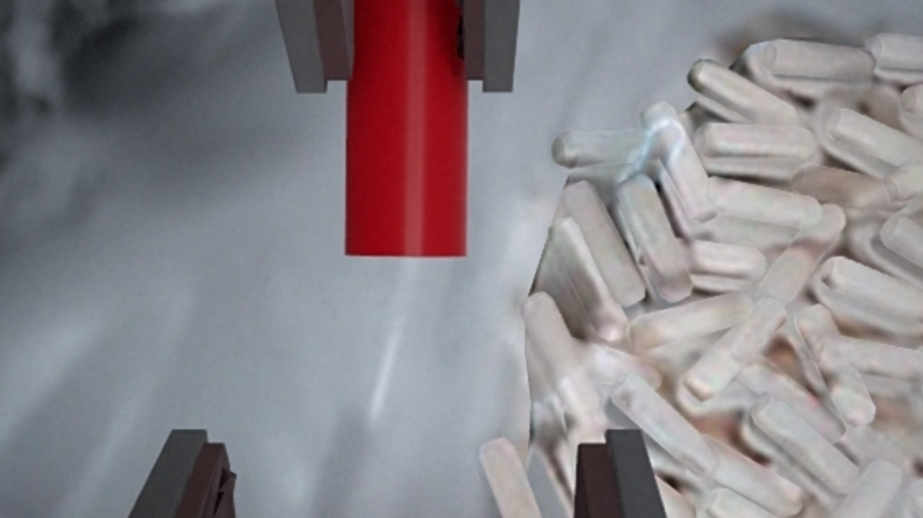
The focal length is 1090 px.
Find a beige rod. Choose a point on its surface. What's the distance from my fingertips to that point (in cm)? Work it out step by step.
Where the fingertips would meet: pixel (408, 514), depth ~ 11.4 cm
Beige rod: pixel (657, 245), depth ~ 26.6 cm
Forward = object depth - fingertip depth = 26.6 - 11.4 = 15.2 cm
Right of the fingertips ~ 5.1 cm
Down from the fingertips ~ -3.5 cm
Distance = sqrt(forward**2 + right**2 + down**2) = sqrt(15.2**2 + 5.1**2 + (-3.5)**2) = 16.4 cm
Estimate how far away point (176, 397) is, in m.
0.24
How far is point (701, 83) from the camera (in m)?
0.28
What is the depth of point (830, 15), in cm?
29.7
